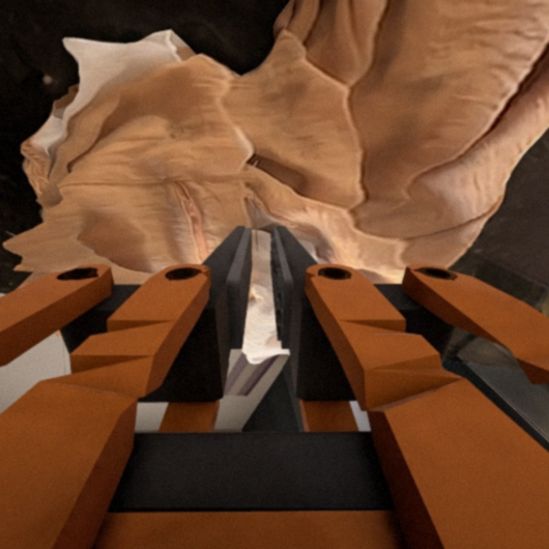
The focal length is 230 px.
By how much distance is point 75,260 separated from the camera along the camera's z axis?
116 millimetres

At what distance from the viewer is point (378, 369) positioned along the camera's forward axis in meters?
0.021

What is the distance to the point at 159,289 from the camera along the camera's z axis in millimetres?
34

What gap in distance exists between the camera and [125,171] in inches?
4.43

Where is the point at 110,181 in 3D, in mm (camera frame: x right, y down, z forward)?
(-85, -47, 110)

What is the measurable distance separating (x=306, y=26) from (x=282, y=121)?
0.153 ft

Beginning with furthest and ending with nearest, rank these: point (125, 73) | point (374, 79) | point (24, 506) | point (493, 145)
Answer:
point (493, 145), point (374, 79), point (125, 73), point (24, 506)

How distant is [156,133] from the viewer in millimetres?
112

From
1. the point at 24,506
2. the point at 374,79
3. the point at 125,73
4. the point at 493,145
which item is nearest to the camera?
the point at 24,506

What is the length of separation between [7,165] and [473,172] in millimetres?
309

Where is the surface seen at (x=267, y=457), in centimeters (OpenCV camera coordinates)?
(-0.1, 1.5, 1.9)

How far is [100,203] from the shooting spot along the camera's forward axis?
4.32 inches

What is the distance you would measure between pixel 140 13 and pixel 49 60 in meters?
0.055

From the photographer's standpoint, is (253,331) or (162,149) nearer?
(162,149)

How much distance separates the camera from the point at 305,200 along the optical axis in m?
0.122

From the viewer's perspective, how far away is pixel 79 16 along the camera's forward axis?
106 millimetres

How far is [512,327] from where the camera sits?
30 millimetres

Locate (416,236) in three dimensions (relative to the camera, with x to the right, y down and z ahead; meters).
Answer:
(0.104, -0.028, 0.173)

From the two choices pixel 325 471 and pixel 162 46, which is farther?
pixel 162 46

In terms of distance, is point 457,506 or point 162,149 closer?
point 457,506

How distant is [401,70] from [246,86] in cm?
8.0

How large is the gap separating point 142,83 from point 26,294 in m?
0.124

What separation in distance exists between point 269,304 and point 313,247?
0.046m
